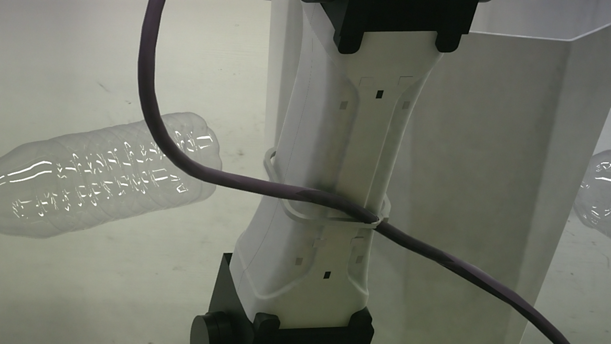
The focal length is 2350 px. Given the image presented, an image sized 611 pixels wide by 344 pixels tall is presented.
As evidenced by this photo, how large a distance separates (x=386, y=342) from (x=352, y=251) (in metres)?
0.20

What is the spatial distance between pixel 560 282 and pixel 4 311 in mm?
397

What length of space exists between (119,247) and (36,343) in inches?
5.52

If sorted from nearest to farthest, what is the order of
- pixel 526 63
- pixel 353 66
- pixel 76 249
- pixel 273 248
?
pixel 353 66, pixel 273 248, pixel 526 63, pixel 76 249

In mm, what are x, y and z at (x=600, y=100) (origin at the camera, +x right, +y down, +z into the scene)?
(170, -41, 1354)

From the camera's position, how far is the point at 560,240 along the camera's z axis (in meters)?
1.70

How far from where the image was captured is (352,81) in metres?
1.12

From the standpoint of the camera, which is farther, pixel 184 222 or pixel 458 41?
pixel 184 222

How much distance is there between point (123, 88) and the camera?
1.81 metres

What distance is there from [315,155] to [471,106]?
177 mm

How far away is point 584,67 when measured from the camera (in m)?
1.31

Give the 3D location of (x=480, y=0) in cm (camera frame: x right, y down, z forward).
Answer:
(8.3, -8.1, 111.0)

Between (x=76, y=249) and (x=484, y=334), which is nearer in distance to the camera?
(x=484, y=334)

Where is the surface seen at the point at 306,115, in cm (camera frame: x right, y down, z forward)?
(0.0, -2.8, 115.4)

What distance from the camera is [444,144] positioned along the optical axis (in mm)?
1312

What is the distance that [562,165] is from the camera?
1.35 metres

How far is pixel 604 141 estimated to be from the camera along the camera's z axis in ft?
6.08

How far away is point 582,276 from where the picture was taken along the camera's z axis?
1.65 meters

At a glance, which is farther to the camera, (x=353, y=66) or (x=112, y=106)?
(x=112, y=106)

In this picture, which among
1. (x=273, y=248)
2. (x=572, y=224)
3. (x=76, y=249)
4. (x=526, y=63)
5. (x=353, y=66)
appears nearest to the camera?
(x=353, y=66)

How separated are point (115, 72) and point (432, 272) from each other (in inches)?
21.16

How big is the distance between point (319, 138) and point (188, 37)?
2.549ft

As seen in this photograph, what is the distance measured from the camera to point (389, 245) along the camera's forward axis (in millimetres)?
1351
